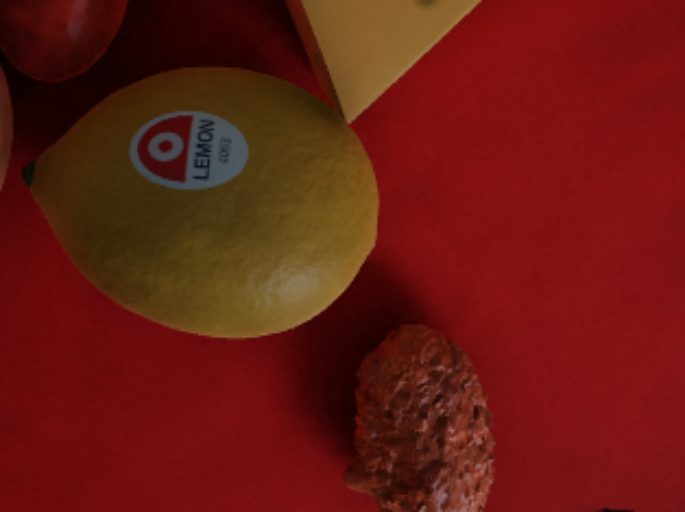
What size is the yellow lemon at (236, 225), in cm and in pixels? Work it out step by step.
Real span ≈ 5.5 cm
Endpoints: (122, 89), (313, 317)
Span in pixels = √((313 - 122)² + (317 - 89)²) = 297 px
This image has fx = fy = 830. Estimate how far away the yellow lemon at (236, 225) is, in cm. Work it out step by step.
Depth = focal length × real span / span in pixels = 830 × 5.5 / 297 = 15.4 cm
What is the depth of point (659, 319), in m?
0.244
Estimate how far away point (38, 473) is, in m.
0.216
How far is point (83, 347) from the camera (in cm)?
20.4
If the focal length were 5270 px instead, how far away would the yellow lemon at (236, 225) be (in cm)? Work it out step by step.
Depth = focal length × real span / span in pixels = 5270 × 5.5 / 297 = 97.6 cm
